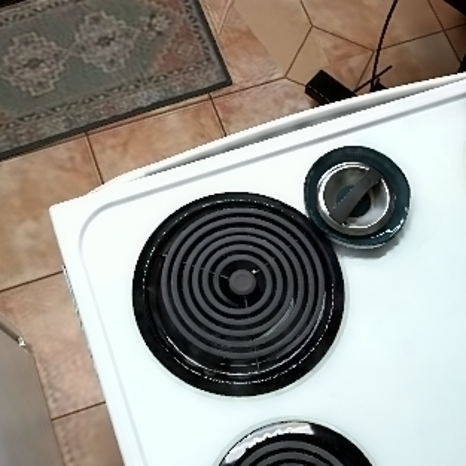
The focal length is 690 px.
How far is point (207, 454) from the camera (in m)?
0.753
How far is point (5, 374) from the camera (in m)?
1.307
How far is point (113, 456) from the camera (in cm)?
161.4
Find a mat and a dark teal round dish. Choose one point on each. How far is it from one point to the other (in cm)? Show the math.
Mat: pixel (39, 82), depth ≈ 189.6 cm
Dark teal round dish: pixel (346, 155), depth ≈ 84.5 cm
Difference across the image ≈ 75.2 cm
Depth difference = 189.6 − 84.5 = 105.1 cm
Total distance = √(difference across the image² + depth difference²) = √(75.2² + 105.1²) = 129.2 cm
